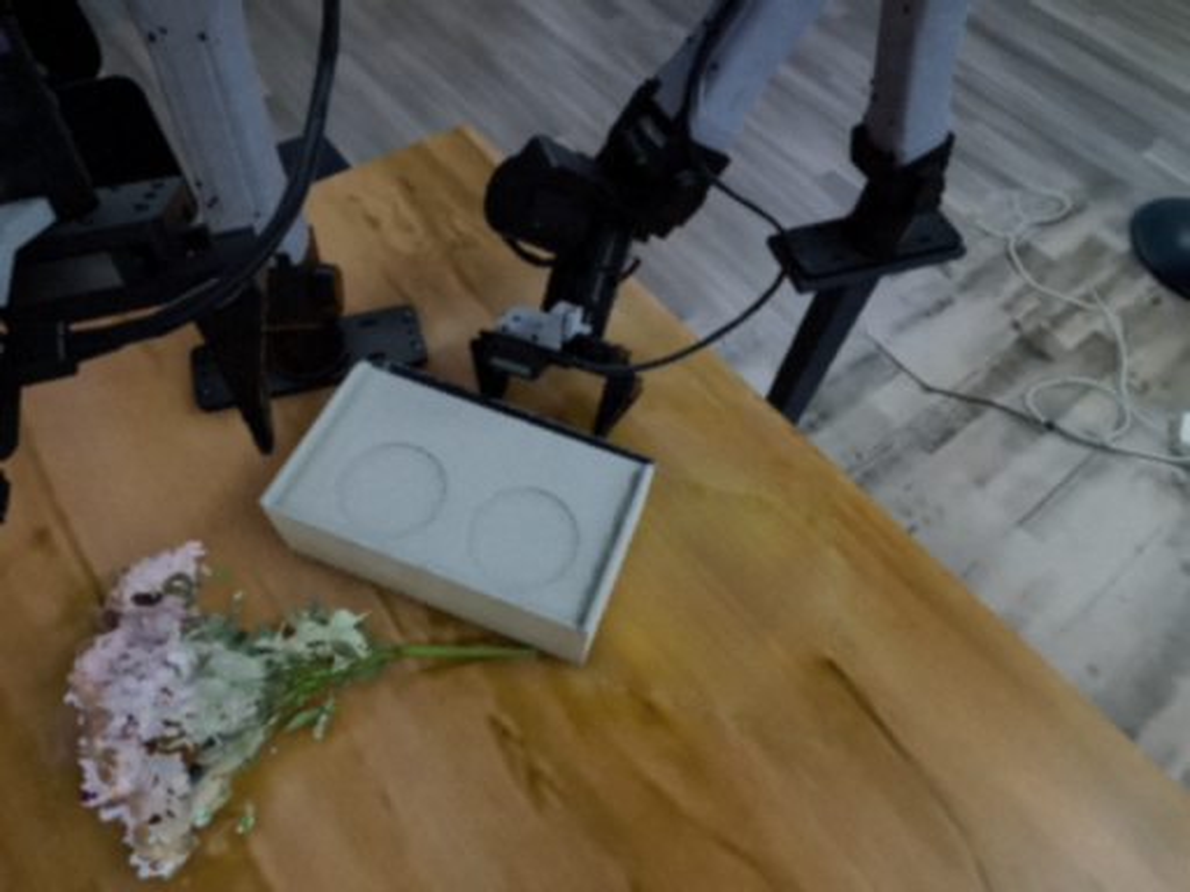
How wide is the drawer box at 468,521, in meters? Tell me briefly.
roughly 0.169 m
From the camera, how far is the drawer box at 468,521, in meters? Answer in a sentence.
That's 0.518 m.
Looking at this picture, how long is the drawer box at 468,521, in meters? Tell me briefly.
Around 0.248 m long.
